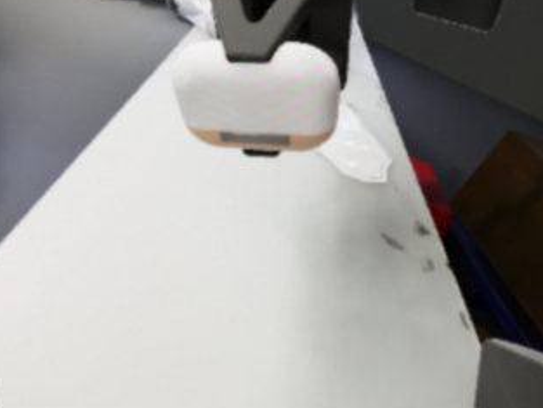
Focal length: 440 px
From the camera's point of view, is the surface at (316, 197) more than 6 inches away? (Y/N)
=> Y
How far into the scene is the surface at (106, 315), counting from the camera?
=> About 8.3 inches
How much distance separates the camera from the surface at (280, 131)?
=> About 6.4 inches
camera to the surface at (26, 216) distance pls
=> About 9.2 inches
